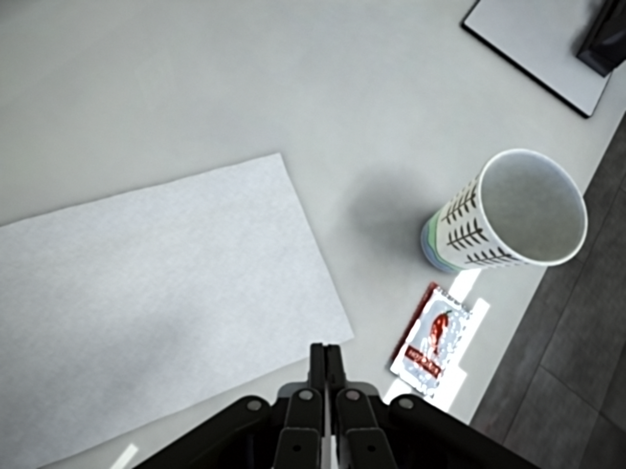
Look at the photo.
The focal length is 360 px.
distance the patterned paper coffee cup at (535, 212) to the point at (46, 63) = 18 in
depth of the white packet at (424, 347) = 13 in
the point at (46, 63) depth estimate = 13 in
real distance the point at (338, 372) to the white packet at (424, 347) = 8 in
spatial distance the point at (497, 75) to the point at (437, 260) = 10 in
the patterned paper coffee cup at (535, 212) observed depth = 12 in
